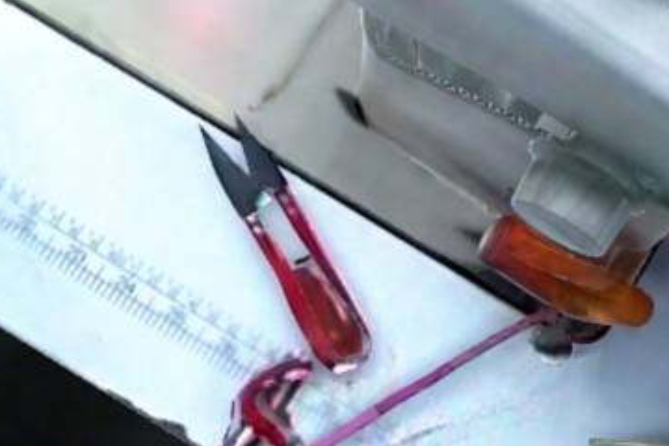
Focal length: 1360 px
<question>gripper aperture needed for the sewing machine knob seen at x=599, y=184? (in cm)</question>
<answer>Approx. 3.7 cm</answer>
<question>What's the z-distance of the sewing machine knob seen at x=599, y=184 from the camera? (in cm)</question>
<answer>Approx. 44.4 cm</answer>
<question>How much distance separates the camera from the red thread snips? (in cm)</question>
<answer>Approx. 57.8 cm</answer>
